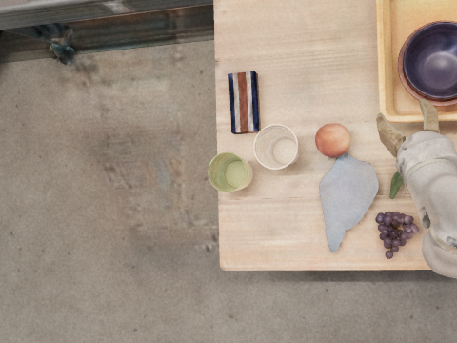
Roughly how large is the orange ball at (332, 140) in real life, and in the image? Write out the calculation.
Physical size ≈ 7.0 cm
Edges: (315, 140), (351, 140)
Apparent size = 351 - 315 = 36 px
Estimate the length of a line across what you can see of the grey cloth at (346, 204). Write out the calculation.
Physical size ≈ 10.9 cm
Edges: (319, 184), (362, 216)
Apparent size = √((362 - 319)² + (216 - 184)²) = 54 px
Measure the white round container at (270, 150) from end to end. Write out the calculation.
Physical size ≈ 8.8 cm
Edges: (270, 124), (281, 168)
Apparent size = √((281 - 270)² + (168 - 124)²) = 45 px
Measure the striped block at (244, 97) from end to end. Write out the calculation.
Physical size ≈ 12.8 cm
Edges: (243, 72), (246, 133)
Apparent size = √((246 - 243)² + (133 - 72)²) = 61 px
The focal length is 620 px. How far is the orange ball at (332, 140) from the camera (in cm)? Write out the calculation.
Distance from the camera = focal length · physical size / apparent size = 620 · 7.0 / 36 = 120.6 cm
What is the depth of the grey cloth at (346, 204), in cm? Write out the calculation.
Distance from the camera = focal length · physical size / apparent size = 620 · 10.9 / 54 = 125.1 cm
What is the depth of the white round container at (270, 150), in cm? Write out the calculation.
Distance from the camera = focal length · physical size / apparent size = 620 · 8.8 / 45 = 121.2 cm
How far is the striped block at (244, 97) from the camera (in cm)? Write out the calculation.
Distance from the camera = focal length · physical size / apparent size = 620 · 12.8 / 61 = 130.1 cm
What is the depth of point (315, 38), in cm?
128.5
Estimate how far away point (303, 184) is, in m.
1.275
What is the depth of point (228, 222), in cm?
131.0
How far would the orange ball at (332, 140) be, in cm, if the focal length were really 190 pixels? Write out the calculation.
Distance from the camera = focal length · physical size / apparent size = 190 · 7.0 / 36 = 36.9 cm
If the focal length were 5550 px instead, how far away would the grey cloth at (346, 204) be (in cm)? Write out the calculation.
Distance from the camera = focal length · physical size / apparent size = 5550 · 10.9 / 54 = 1120.3 cm
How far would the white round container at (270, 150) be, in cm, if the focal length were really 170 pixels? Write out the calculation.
Distance from the camera = focal length · physical size / apparent size = 170 · 8.8 / 45 = 33.2 cm
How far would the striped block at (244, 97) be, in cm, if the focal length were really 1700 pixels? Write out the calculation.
Distance from the camera = focal length · physical size / apparent size = 1700 · 12.8 / 61 = 356.7 cm
